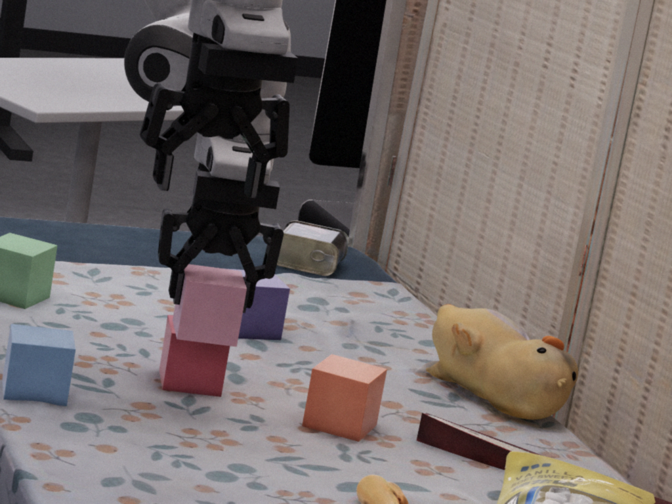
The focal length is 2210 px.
### what depth is the dark red slab at
[feet] Format: JSON
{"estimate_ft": 8.3}

### Let's figure out how wide the pink cube at <222, 313> is. [feet] Format: JSON
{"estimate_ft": 0.2}

### The blue cube at <38, 377> less wide than 0.1 ft? Format: JSON
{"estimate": false}

